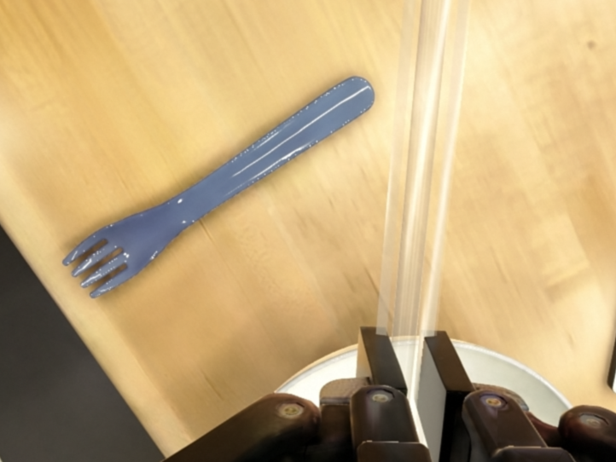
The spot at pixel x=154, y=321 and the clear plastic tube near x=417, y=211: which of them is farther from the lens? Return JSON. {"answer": "spot at pixel x=154, y=321"}
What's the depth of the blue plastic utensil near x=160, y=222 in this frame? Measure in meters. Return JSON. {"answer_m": 0.311}
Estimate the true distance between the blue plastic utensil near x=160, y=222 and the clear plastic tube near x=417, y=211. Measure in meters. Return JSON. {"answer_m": 0.184}
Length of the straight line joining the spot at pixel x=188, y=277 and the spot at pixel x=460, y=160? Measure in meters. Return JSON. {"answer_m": 0.151}
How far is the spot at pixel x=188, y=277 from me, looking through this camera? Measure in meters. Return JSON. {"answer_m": 0.328}
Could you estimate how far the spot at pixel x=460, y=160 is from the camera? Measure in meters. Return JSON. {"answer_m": 0.315}
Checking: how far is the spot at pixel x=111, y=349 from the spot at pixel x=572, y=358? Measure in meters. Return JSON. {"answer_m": 0.254}
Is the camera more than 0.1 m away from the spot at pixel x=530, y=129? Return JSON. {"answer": true}
